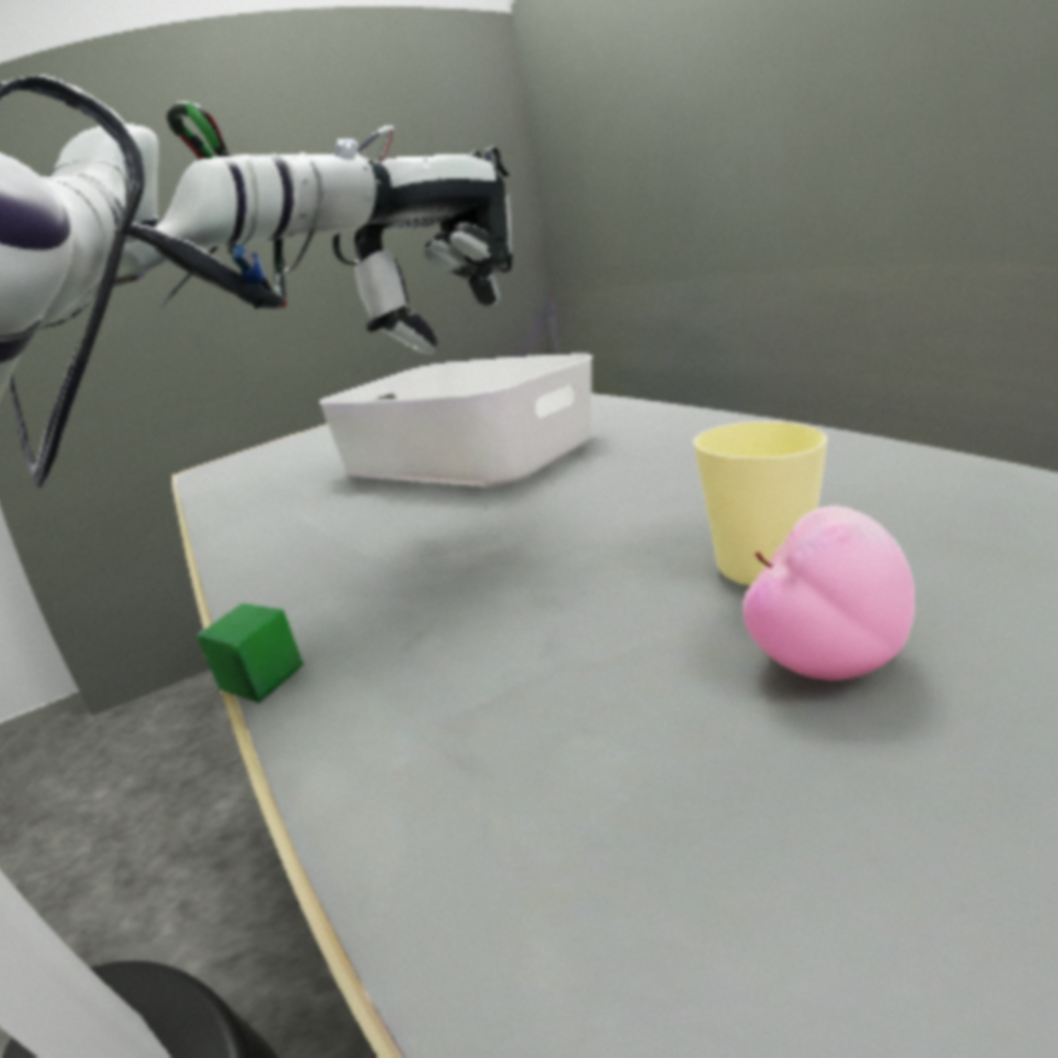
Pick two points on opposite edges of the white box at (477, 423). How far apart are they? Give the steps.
Physical size ≈ 28.7 cm
Edges: (333, 435), (590, 415)
Size in pixels = √((590 − 333)² + (435 − 415)²) = 258 px
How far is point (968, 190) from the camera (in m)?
0.919
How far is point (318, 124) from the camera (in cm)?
158.4
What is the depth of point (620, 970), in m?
0.162
